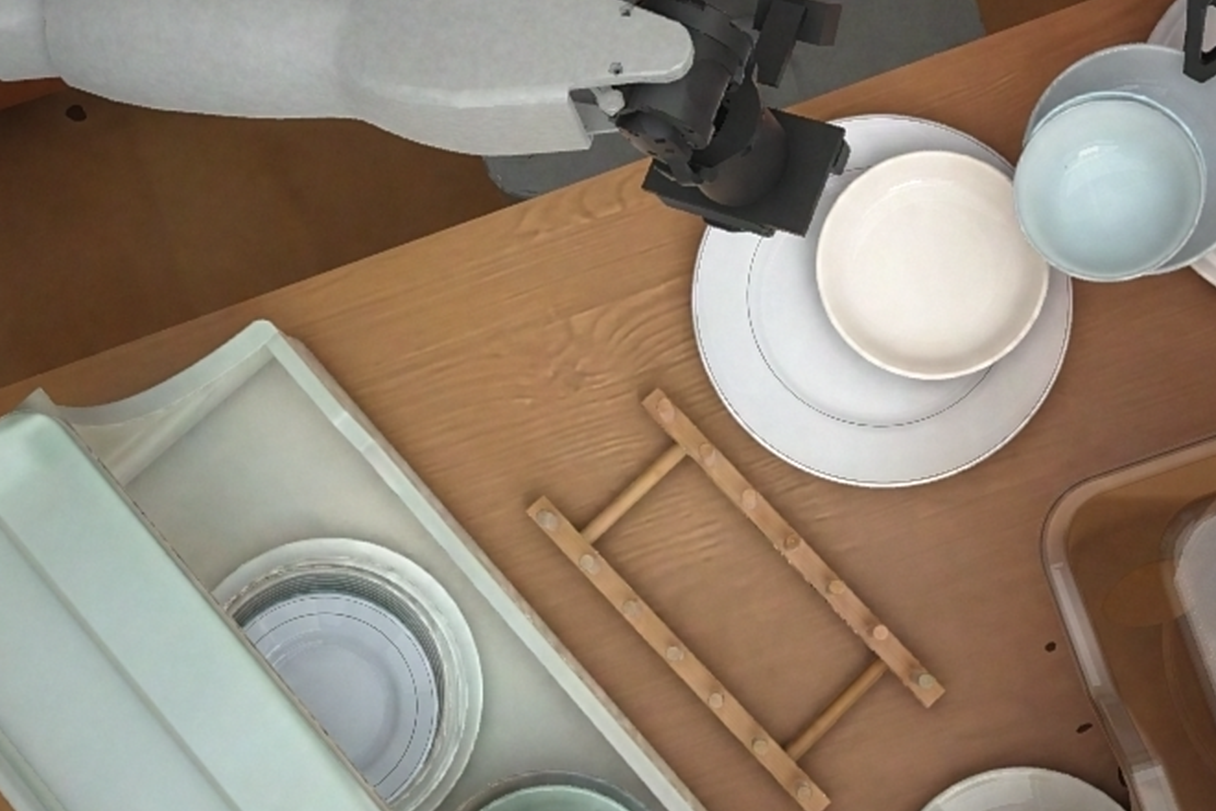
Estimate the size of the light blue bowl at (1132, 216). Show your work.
Real size ≈ 11.6 cm
Edges: (1013, 189), (1204, 189)
Size in pixels = 1204 − 1013 = 191 px
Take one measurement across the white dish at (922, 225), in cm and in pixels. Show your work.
Real size ≈ 15.1 cm
Edges: (881, 162), (975, 371)
Size in pixels = √((975 − 881)² + (371 − 162)²) = 229 px
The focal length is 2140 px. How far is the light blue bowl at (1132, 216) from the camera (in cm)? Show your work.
Depth = focal length × real size / size in pixels = 2140 × 11.6 / 191 = 130.0 cm
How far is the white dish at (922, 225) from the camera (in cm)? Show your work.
Depth = focal length × real size / size in pixels = 2140 × 15.1 / 229 = 141.1 cm
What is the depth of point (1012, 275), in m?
1.410
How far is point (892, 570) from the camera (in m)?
1.407
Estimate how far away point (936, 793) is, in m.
1.381
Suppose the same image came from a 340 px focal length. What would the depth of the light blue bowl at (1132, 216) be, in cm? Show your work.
Depth = focal length × real size / size in pixels = 340 × 11.6 / 191 = 20.6 cm
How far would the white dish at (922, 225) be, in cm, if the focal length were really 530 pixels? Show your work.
Depth = focal length × real size / size in pixels = 530 × 15.1 / 229 = 34.9 cm
